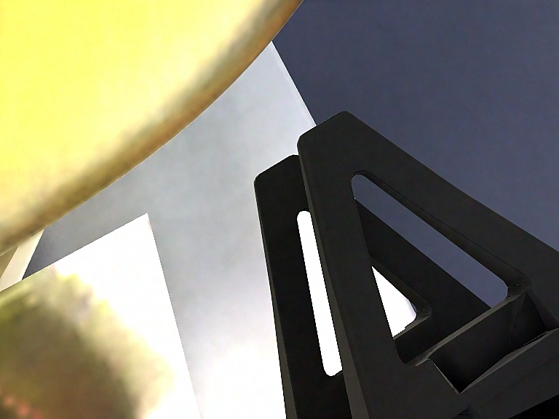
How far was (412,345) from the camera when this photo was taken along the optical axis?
0.431 meters

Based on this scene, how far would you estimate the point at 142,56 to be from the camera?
1.635ft

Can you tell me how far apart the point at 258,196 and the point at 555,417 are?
0.100m

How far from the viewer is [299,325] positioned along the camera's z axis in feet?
1.392

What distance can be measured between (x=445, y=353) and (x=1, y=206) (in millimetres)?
185

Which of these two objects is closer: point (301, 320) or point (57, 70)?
point (301, 320)

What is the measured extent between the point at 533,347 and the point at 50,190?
19.8cm

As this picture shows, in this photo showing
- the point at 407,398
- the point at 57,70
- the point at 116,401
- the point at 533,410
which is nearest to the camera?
the point at 407,398

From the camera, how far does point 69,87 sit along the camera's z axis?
19.32 inches

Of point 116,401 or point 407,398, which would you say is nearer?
point 407,398

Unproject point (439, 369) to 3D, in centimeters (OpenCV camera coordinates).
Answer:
(3.7, 3.7, 35.1)

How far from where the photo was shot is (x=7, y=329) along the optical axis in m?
0.520

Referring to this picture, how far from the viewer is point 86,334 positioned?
0.523 m

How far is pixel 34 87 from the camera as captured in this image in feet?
1.595

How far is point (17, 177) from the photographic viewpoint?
486 millimetres

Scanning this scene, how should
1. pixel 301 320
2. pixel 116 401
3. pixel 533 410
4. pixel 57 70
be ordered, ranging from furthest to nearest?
pixel 116 401
pixel 57 70
pixel 301 320
pixel 533 410

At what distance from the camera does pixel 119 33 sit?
0.496 m

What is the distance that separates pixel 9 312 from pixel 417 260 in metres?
0.159

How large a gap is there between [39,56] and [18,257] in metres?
0.107

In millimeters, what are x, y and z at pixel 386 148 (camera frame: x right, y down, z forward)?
(25, -15, 366)

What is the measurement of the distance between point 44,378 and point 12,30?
12.0 centimetres

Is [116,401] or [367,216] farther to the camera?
[116,401]

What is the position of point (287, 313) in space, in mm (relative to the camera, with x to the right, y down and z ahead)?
(2, 29, 424)
